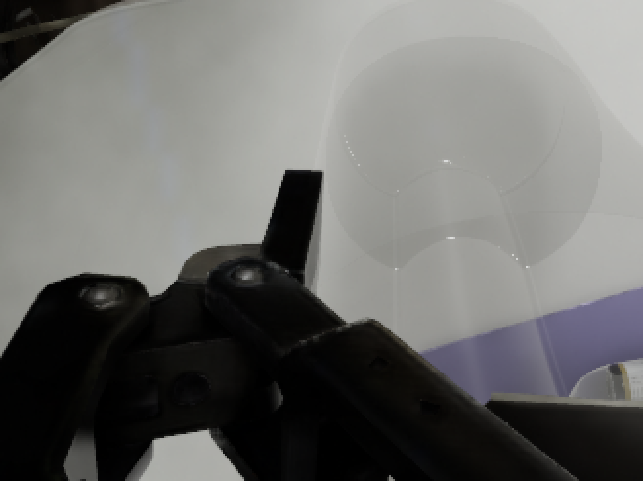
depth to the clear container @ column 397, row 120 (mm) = 184
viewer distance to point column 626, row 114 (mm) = 361
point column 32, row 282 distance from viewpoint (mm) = 429
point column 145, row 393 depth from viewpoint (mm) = 118
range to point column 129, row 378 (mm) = 114
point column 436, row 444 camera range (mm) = 83
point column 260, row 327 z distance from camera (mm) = 107
